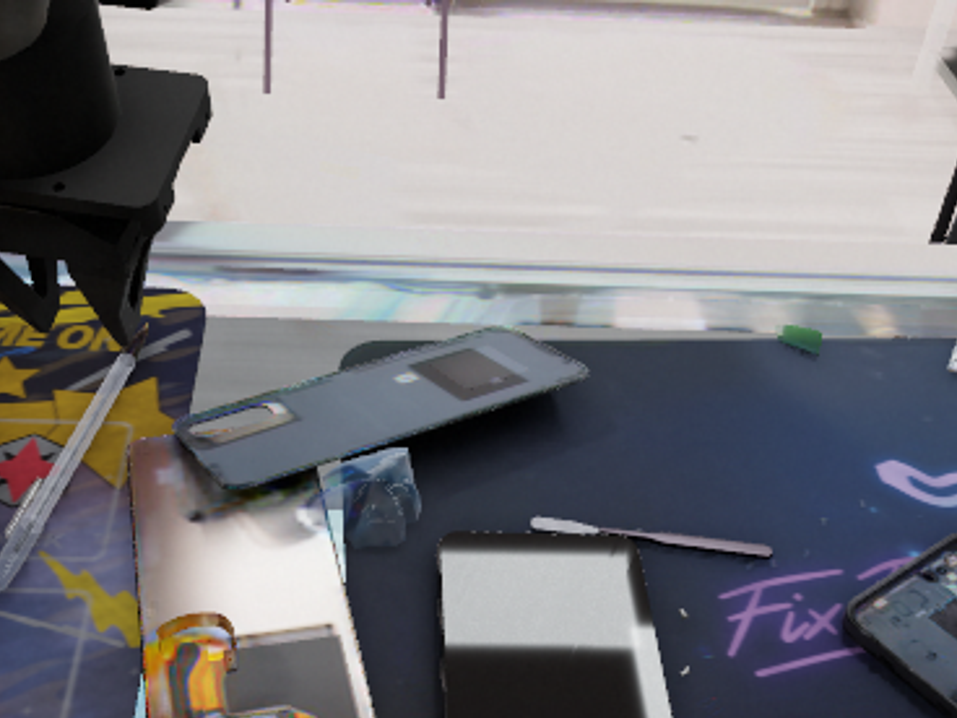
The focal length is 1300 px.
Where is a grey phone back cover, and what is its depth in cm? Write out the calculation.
Location: (445, 370)
Opposite edges: (197, 457), (559, 351)
Size in the image = sqrt((559 - 197)^2 + (457 - 351)^2) = 377 px
Actual size: about 16.0 cm
Depth = focal length * actual size / size in the image = 1300 * 16.0 / 377 = 55.2 cm
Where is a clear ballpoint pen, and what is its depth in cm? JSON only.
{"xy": [11, 558], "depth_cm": 46.0}
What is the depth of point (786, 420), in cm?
54.6
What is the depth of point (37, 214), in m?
0.409
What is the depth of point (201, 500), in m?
0.494
